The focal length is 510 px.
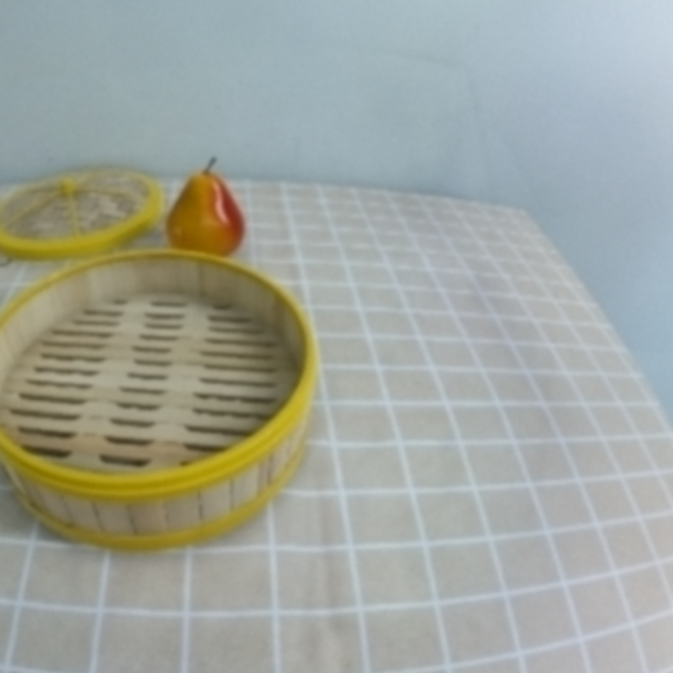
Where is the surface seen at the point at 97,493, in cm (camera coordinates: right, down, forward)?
(-11.1, 7.4, 21.4)

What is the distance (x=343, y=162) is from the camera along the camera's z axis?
67.1 cm

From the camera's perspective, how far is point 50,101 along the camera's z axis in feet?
1.79

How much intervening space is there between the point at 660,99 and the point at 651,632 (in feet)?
2.38

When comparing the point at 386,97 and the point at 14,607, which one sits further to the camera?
the point at 386,97

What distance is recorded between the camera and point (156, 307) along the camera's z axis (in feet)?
1.25

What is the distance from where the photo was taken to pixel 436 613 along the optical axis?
25.9 centimetres

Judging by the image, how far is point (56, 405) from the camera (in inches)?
11.38

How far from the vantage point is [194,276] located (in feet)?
1.27

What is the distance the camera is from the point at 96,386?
1.010ft

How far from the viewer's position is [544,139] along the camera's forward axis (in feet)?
2.21

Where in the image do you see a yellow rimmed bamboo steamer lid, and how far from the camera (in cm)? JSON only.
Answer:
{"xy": [97, 196], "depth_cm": 52.1}

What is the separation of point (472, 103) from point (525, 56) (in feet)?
0.34

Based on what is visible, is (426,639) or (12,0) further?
(12,0)

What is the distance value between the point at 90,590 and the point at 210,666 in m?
0.08

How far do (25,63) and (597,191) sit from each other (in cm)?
83.8

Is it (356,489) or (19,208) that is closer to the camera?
(356,489)

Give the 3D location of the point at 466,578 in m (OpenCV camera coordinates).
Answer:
(0.084, 0.141, 0.278)

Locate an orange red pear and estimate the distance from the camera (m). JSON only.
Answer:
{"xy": [206, 219], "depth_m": 0.445}
